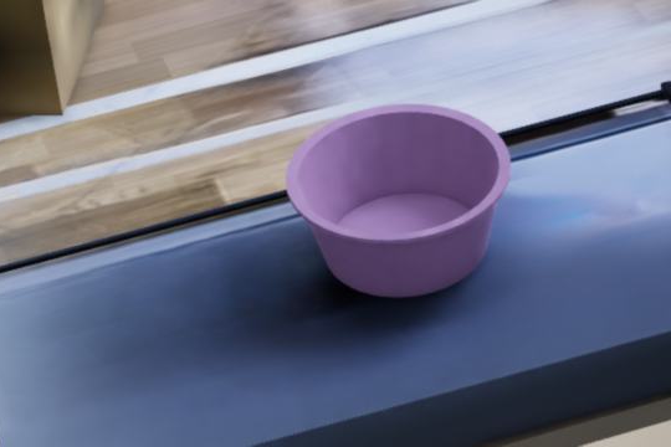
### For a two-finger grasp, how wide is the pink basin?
0.29 m

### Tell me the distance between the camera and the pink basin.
4.53 m

